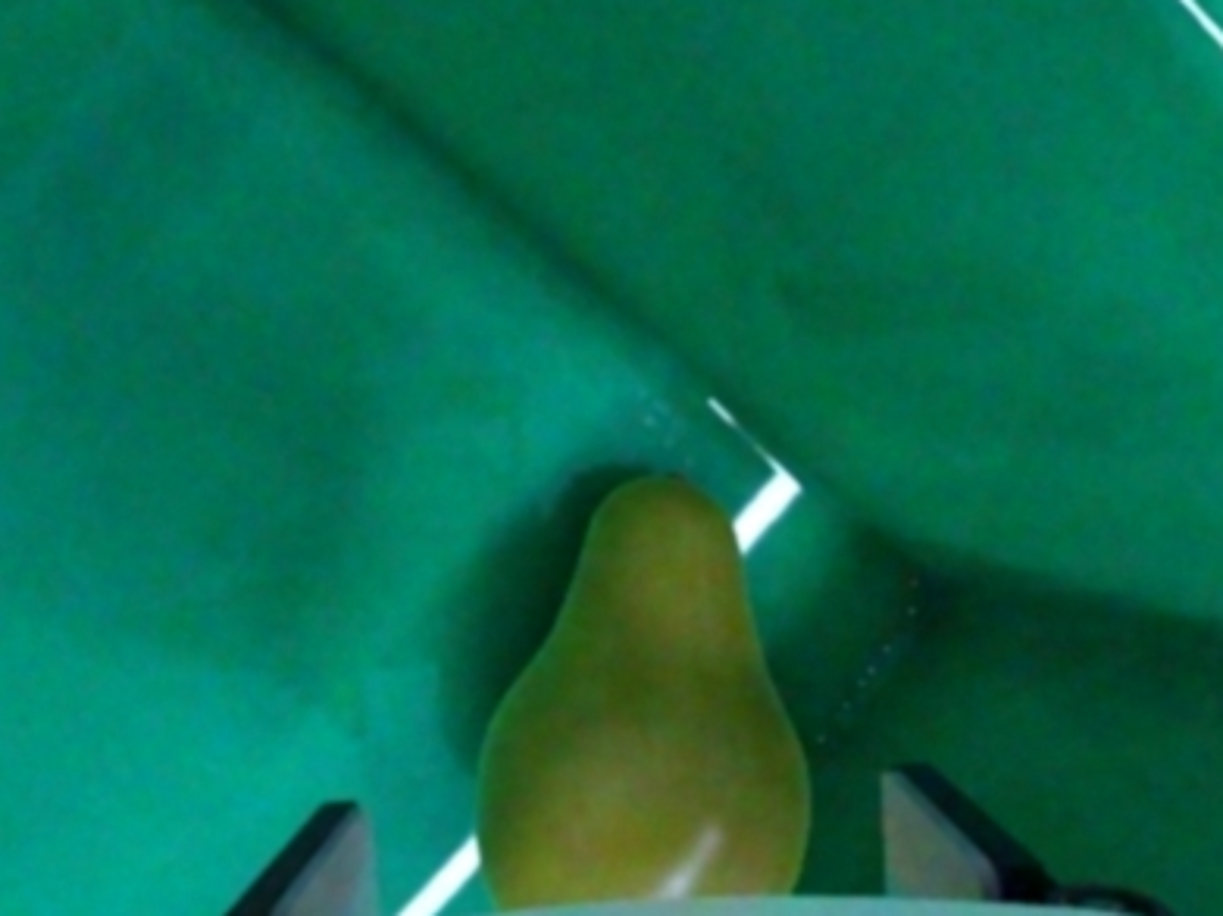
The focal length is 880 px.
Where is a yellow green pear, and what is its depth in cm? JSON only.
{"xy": [689, 723], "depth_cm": 14.7}
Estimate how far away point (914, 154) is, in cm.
10.3
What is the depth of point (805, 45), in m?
0.098
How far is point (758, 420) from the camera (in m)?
0.196
